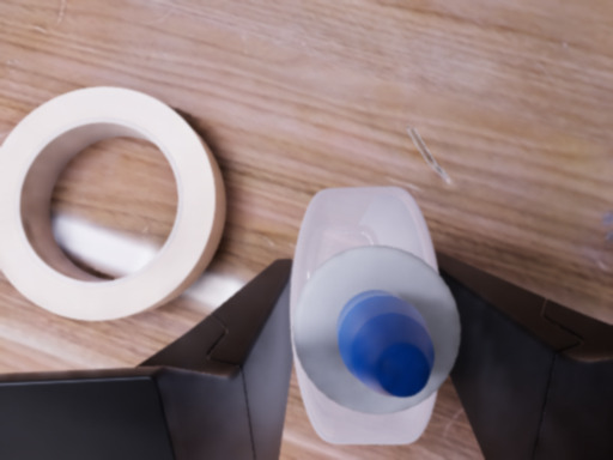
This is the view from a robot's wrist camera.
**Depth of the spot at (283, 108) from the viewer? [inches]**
9.5 in.

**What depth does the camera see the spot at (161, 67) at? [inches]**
9.7 in.

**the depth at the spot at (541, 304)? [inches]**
2.8 in.

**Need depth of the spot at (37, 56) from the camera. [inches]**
9.8 in.

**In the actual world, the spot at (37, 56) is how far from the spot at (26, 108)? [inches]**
1.2 in.

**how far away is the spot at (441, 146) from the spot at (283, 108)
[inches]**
3.5 in.

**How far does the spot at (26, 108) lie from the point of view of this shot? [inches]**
9.7 in.

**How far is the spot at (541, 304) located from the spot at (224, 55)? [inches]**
8.8 in.

